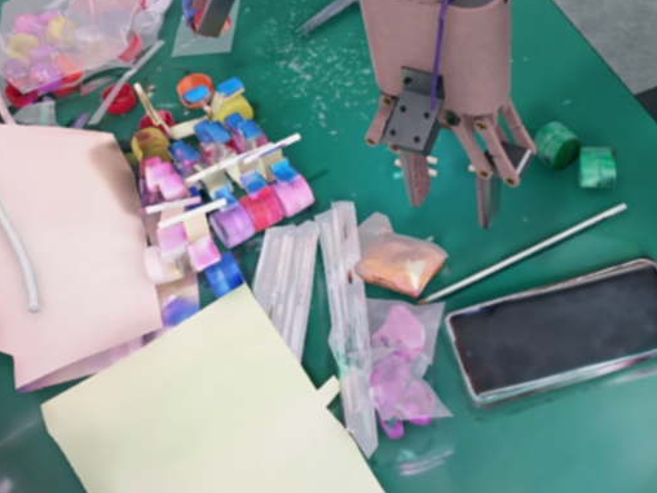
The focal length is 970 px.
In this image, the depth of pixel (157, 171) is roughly 794 mm.
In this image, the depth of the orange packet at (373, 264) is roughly 734 mm.
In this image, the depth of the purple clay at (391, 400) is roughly 659 mm.
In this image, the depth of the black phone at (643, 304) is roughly 690 mm.
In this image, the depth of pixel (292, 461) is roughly 664 mm.
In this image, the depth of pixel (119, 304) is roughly 759 mm.
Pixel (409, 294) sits 722 mm from the camera.
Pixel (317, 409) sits 681 mm from the camera.
